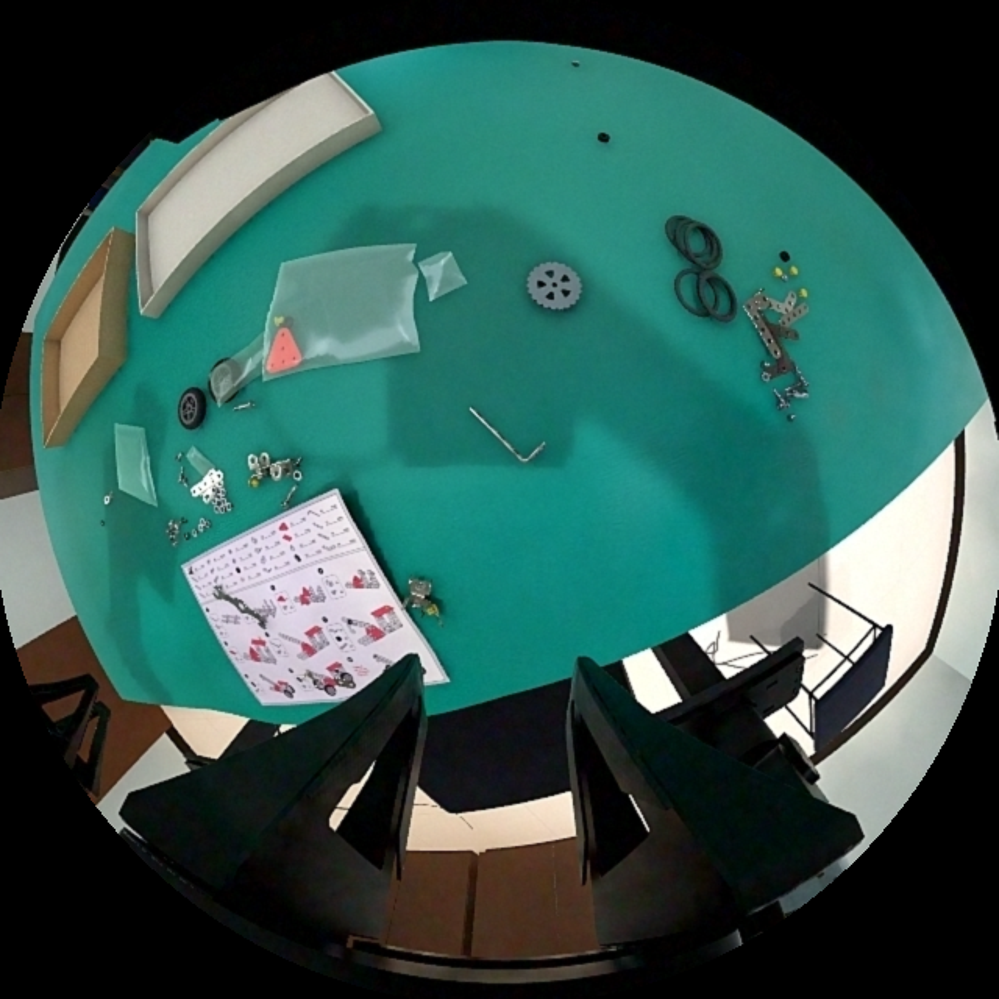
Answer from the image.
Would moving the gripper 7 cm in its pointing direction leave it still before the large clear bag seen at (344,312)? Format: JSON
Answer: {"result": true}
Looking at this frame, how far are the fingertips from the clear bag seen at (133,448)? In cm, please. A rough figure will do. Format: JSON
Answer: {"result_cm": 40}
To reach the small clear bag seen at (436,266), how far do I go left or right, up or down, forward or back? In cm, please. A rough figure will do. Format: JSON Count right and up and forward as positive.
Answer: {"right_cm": -4, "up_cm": 16, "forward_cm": 15}
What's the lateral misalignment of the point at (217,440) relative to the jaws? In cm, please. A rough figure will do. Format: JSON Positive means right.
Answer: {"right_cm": -23}
